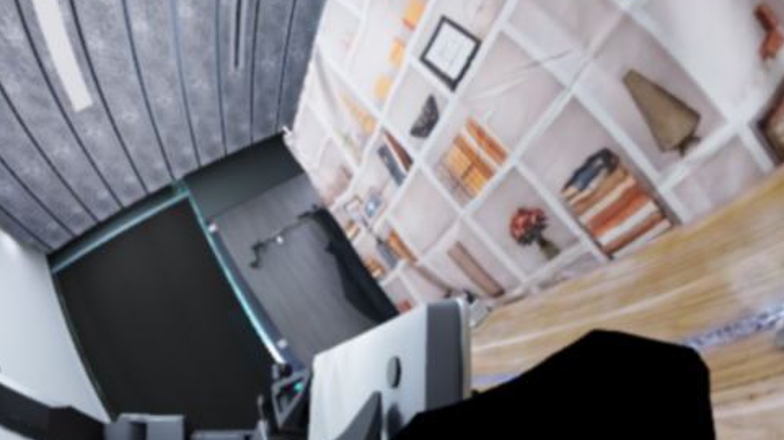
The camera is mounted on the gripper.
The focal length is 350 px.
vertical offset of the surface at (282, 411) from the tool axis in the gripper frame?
down: 9.0 in
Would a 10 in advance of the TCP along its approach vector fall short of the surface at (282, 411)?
no
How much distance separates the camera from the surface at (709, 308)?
8.6 in
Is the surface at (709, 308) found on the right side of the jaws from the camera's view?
yes
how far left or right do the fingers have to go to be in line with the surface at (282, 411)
left: 6.4 in
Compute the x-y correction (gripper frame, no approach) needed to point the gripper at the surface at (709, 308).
right: 10.2 in and down: 1.6 in
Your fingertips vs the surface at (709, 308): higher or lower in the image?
lower
